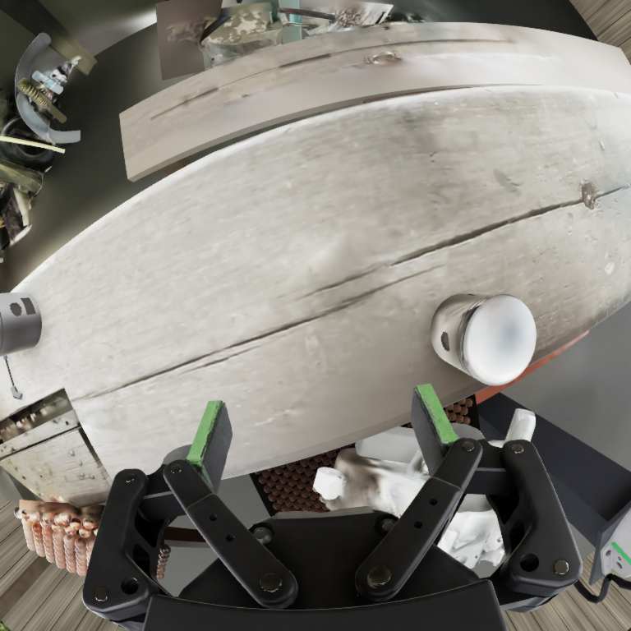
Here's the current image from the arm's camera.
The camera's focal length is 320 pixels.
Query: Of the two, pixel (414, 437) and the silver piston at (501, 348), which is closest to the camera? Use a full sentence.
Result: Comparing pixel (414, 437) with the silver piston at (501, 348), the nearer to the camera is the silver piston at (501, 348).
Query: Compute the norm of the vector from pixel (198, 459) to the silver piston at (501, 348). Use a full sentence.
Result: The 3D distance between pixel (198, 459) and the silver piston at (501, 348) comes to 0.201 meters.
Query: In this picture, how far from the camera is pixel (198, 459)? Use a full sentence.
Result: The distance from the camera to pixel (198, 459) is 0.105 meters.
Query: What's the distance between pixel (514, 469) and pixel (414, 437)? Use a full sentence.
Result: Taking depth into account, pixel (514, 469) and pixel (414, 437) are 0.511 meters apart.
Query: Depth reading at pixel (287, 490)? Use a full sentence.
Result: Pixel (287, 490) is at a depth of 0.605 meters.
